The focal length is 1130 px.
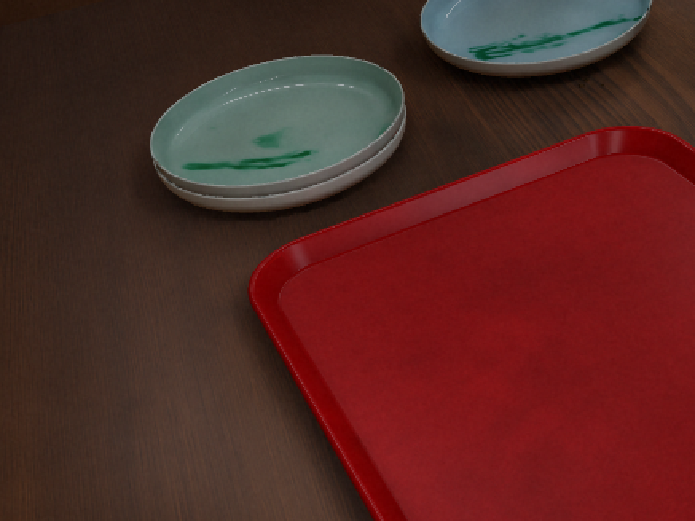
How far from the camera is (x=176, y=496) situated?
57.7 centimetres

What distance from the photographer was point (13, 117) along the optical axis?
973 mm

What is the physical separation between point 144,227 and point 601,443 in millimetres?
378

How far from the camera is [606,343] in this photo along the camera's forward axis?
1.976 feet

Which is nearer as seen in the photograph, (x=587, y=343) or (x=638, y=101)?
(x=587, y=343)

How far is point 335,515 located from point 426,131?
1.196 ft

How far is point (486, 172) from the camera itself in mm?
739

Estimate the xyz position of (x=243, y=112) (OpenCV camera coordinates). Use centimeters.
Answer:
(-7.9, -11.3, 87.2)

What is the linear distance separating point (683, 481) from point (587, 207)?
23.6 cm

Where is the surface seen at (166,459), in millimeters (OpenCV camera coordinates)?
(-94, 104, 600)

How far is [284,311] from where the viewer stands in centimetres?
67.8

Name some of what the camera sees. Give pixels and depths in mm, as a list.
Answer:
- red tray [571,375]: 587 mm

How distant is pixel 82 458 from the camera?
2.011ft

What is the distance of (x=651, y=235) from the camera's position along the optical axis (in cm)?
67.3

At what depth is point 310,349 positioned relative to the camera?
2.115 feet

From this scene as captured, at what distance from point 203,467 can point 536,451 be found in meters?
0.171

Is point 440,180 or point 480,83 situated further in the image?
point 480,83

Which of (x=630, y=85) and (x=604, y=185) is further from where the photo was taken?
(x=630, y=85)
